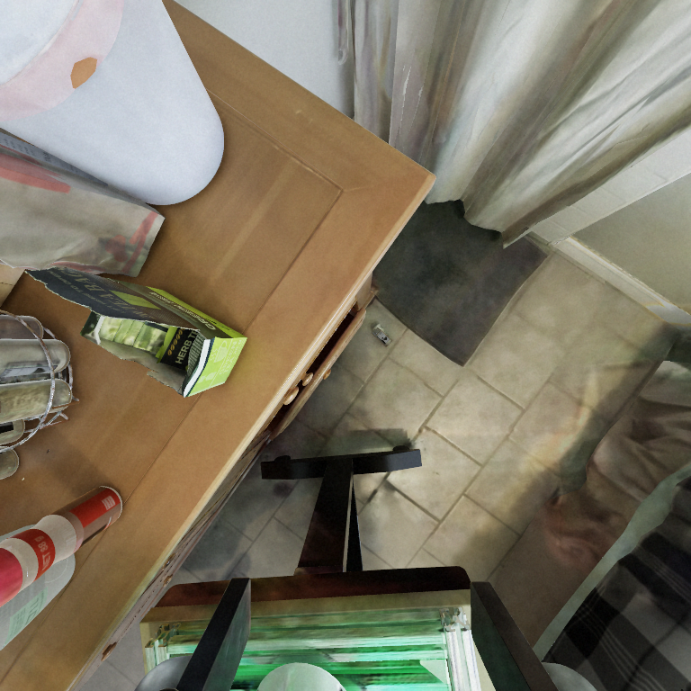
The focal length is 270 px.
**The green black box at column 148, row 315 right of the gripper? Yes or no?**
no

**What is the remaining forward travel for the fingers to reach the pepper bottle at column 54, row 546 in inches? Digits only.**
6.8

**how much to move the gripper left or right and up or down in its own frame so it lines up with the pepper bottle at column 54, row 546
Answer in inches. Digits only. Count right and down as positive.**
(-12.3, 4.1)

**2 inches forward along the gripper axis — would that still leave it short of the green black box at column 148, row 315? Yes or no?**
yes

